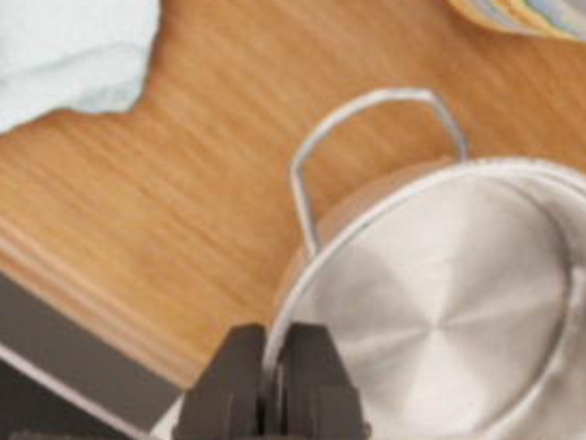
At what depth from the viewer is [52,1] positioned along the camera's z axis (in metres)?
0.15

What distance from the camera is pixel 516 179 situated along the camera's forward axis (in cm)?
15.7

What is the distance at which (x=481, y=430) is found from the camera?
0.18 metres

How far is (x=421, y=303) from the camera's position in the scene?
0.544 ft

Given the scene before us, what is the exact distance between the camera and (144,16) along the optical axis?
161 mm

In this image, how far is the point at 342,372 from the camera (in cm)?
12.3

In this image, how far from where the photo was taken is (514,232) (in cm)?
16.5
